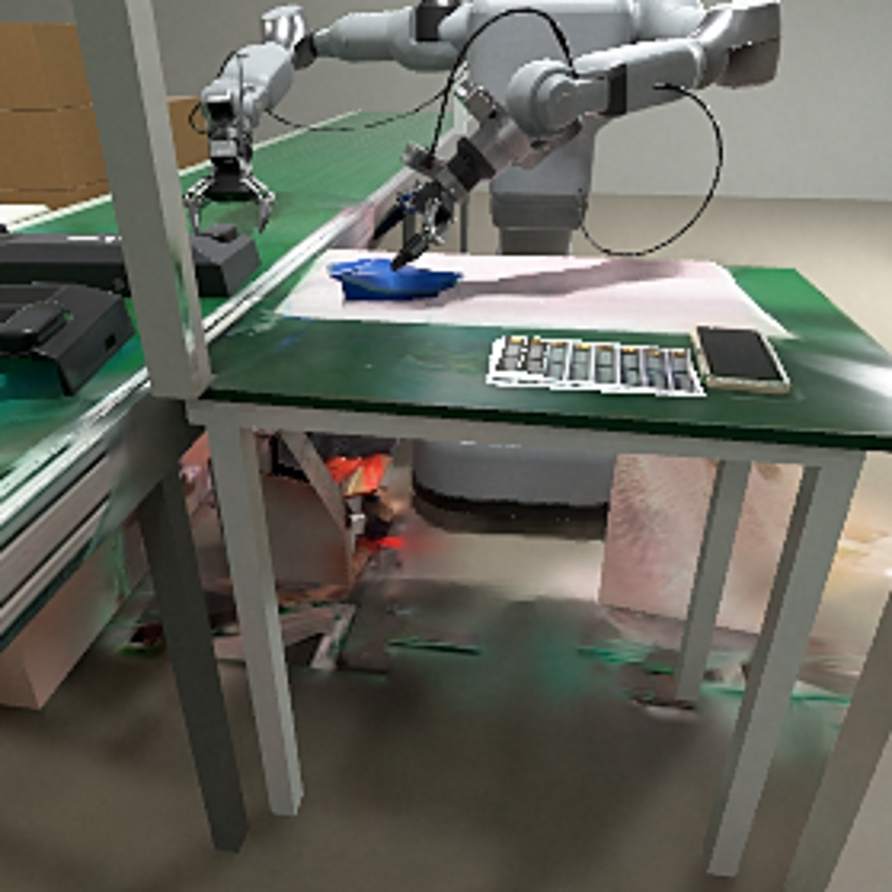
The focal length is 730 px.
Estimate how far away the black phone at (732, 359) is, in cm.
81.3
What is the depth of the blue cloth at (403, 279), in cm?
105.1
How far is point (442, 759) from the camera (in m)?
1.269
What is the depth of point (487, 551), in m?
1.785
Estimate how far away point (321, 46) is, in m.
1.531
